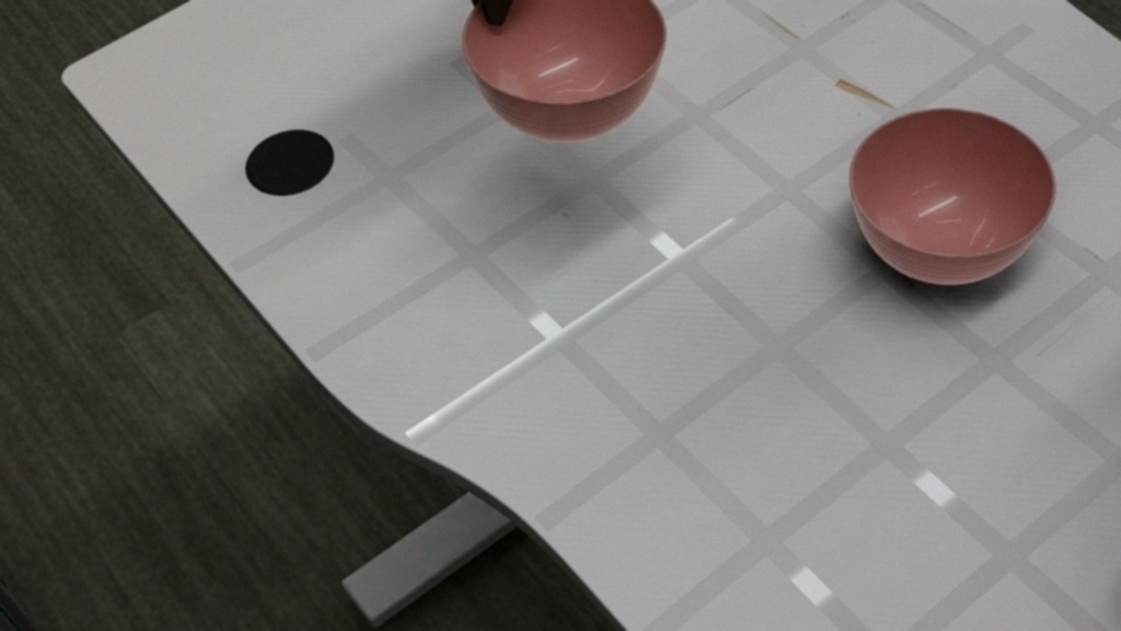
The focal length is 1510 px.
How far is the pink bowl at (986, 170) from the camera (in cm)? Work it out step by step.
True size ≈ 11.5 cm
Edges: (851, 196), (1055, 196)
Apparent size = 1055 - 851 = 204 px
Distance = focal length · true size / apparent size = 1510 · 11.5 / 204 = 85.1 cm
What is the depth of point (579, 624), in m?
1.555
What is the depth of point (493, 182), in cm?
98.6
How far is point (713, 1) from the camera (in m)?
1.074
